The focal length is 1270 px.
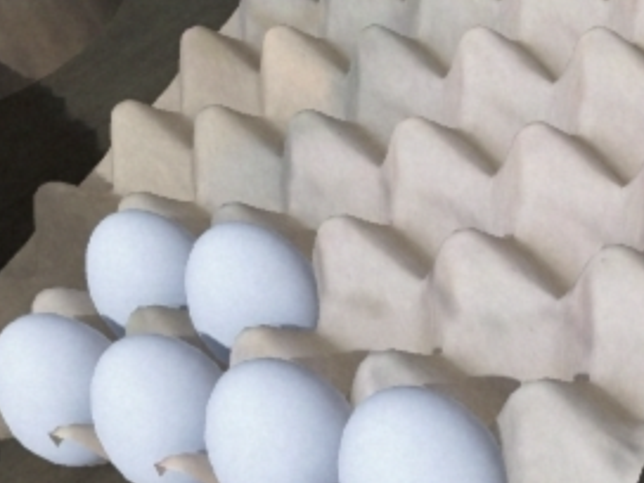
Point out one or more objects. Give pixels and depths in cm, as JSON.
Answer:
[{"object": "egg", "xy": [221, 273], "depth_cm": 38.4}, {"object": "white eggs", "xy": [413, 460], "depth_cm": 29.8}]

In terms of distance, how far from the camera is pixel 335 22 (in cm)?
52.5

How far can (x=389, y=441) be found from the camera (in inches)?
11.79

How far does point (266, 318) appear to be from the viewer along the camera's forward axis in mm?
387

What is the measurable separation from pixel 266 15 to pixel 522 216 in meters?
0.209

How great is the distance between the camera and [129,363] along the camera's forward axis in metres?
0.362

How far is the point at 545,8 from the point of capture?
46.1 cm

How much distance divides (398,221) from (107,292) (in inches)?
3.80

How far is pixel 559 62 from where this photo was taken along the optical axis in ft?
1.525

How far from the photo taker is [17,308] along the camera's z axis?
1.527 feet

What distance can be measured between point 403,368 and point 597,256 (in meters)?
0.060

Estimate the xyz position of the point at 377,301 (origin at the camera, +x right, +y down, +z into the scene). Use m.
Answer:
(0.017, 0.019, 0.394)

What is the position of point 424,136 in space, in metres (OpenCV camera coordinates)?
(0.034, -0.034, 0.414)

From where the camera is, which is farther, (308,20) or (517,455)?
(308,20)

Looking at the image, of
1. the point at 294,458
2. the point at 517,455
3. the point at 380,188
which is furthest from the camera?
the point at 380,188

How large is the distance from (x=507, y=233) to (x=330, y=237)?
56 mm

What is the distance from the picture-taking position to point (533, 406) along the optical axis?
0.305 m

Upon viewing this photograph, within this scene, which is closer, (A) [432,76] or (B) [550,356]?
(B) [550,356]
